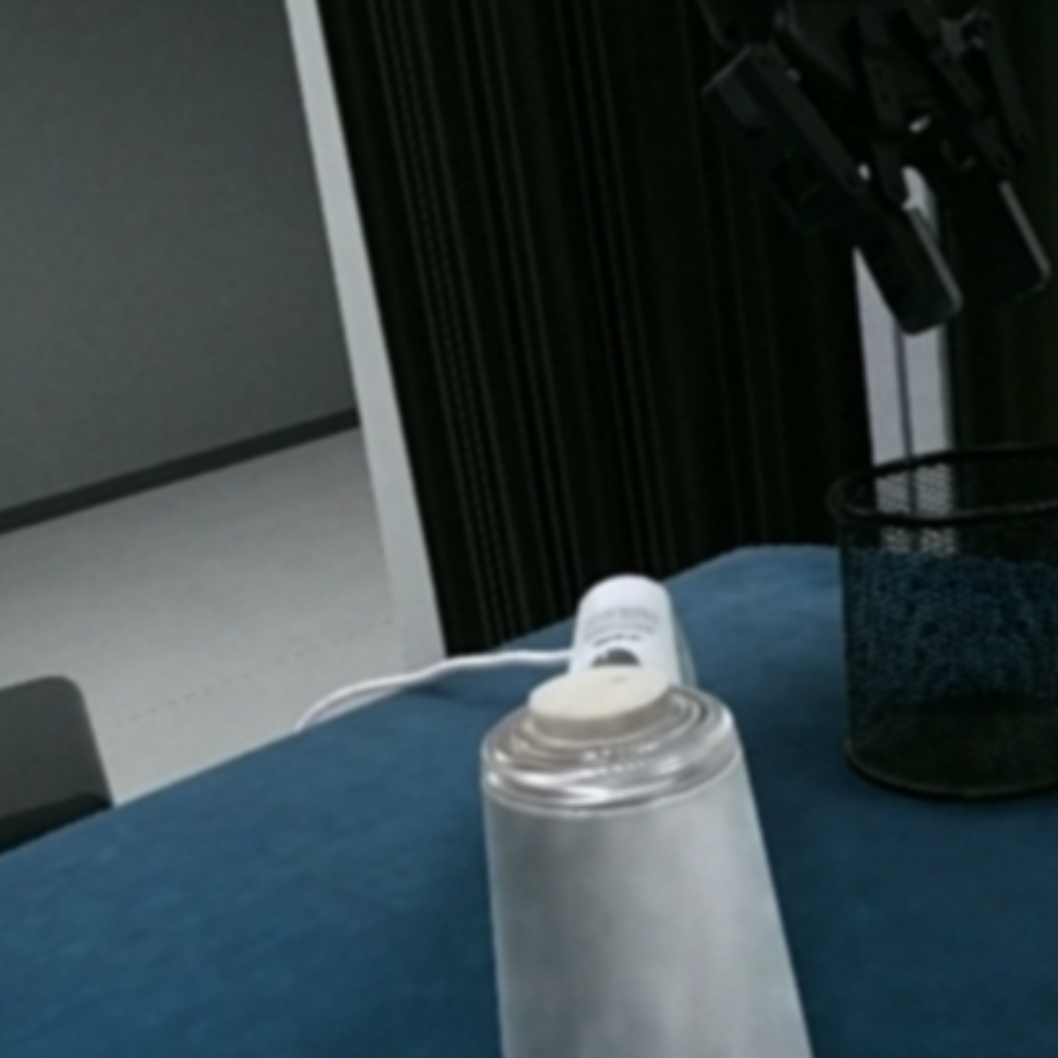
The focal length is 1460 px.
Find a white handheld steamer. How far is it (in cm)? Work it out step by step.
Pixel: (630, 1012)
Edges: (494, 940), (769, 874)
Apparent size = sqrt((769 - 494)**2 + (940 - 874)**2) = 283 px
Physical size ~ 6.1 cm
Distance from the camera = focal length * physical size / apparent size = 1460 * 6.1 / 283 = 31.5 cm
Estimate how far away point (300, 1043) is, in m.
0.404
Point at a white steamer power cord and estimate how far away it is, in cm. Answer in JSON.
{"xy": [432, 671], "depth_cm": 65.4}
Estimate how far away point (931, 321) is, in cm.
48.1
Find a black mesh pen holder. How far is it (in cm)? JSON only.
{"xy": [1054, 762], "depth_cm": 45.4}
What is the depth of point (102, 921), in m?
0.500
